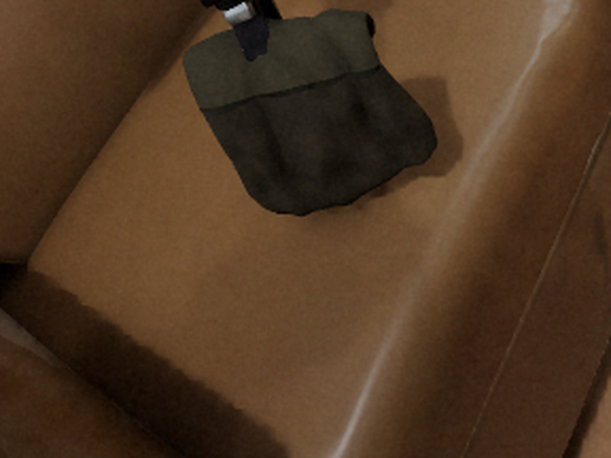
Q1. farther from camera: the dark green clothing at (278, 107) or point (363, 270)? Answer in JSON.
A1. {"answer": "point (363, 270)"}

Q2. What's the range from the camera to point (412, 1), in mm? Answer in JSON.
A2. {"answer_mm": 663}

Q3. distance from camera to point (88, 280), in mm? Answer in JSON.
A3. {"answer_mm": 734}

Q4. I'd like the distance from the camera to point (472, 336). Use mm. Answer in JSON.
A4. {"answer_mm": 552}

Q5. please estimate depth for point (15, 181)
Use mm. Answer in JSON.
A5. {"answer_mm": 804}

